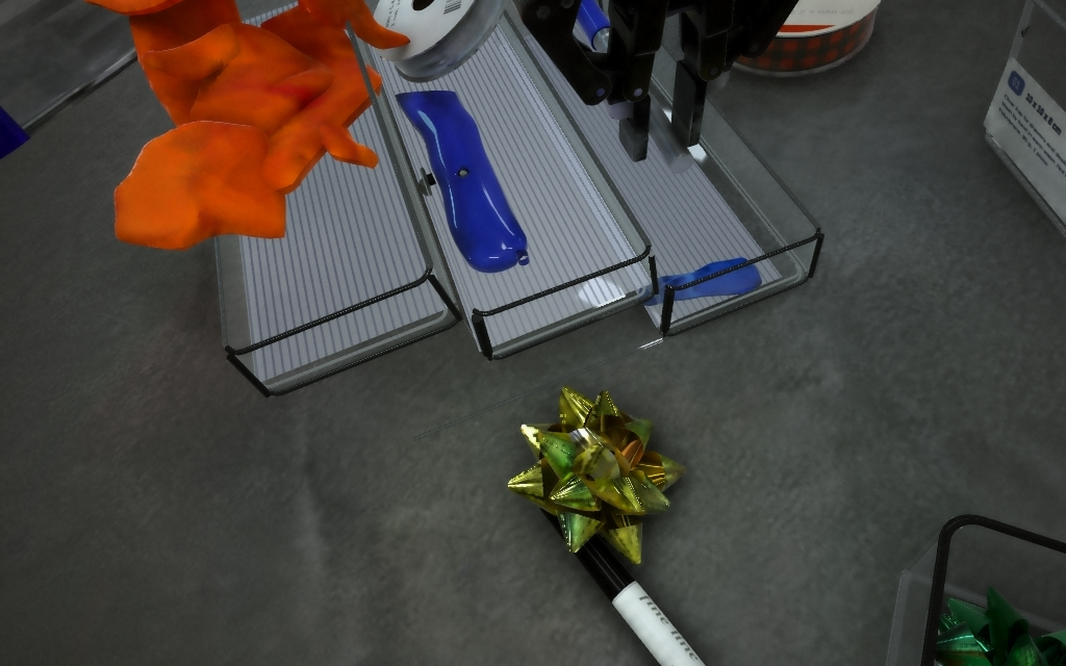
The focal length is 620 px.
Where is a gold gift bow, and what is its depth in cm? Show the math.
Pixel: (578, 487)
Endpoints: (525, 439), (667, 511)
Apparent size = sqrt((667 - 525)^2 + (511 - 439)^2) = 159 px
True size: about 6.0 cm
Distance = focal length * true size / apparent size = 620 * 6.0 / 159 = 23.4 cm
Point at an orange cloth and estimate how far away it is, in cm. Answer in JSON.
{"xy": [219, 65], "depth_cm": 25.3}
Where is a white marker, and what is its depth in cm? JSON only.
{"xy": [645, 623], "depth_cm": 21.8}
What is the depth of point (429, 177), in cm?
29.7
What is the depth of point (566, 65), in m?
0.258
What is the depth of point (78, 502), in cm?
29.7
